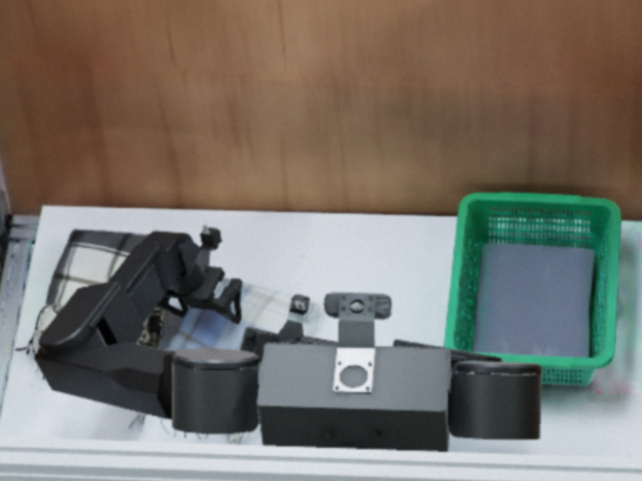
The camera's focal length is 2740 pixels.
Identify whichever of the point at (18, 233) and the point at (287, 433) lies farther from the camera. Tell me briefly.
The point at (18, 233), I'd say.
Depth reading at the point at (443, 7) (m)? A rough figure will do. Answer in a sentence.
It's roughly 4.3 metres from the lens.
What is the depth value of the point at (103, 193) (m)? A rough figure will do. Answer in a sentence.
It's roughly 4.7 metres from the lens.
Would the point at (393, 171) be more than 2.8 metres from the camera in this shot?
Yes.
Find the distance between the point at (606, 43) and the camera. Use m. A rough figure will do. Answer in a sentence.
That's 4.3 metres.
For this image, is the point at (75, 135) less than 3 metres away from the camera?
No.
